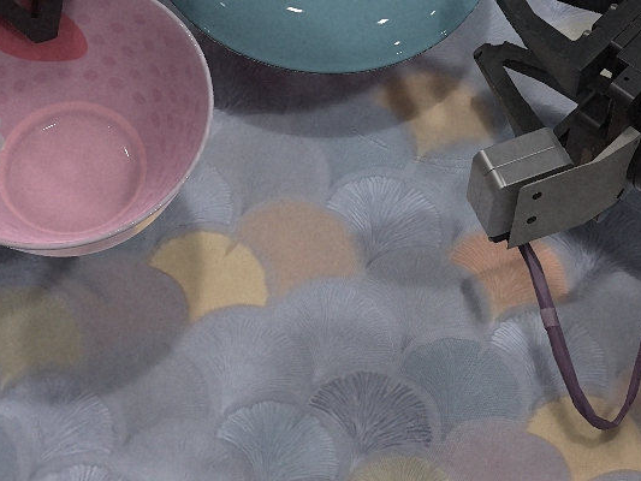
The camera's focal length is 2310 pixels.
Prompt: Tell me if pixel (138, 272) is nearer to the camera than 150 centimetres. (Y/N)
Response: Y

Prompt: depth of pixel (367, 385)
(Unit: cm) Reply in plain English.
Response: Looking through the camera, pixel (367, 385) is about 109.8 centimetres away.

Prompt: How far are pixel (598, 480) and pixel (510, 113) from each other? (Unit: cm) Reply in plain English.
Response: A straight line from pixel (598, 480) to pixel (510, 113) would be 18.5 centimetres long.

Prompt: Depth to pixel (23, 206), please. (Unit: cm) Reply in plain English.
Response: The picture puts pixel (23, 206) at a depth of 106.2 centimetres.

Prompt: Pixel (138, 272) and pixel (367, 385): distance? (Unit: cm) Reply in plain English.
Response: Pixel (138, 272) and pixel (367, 385) sit about 12.4 centimetres from each other.

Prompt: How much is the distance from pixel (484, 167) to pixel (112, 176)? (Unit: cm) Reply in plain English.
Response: Measured point to point, pixel (484, 167) and pixel (112, 176) are 17.3 centimetres apart.

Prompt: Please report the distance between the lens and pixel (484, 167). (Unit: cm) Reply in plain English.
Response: The range from the camera to pixel (484, 167) is 104.2 centimetres.

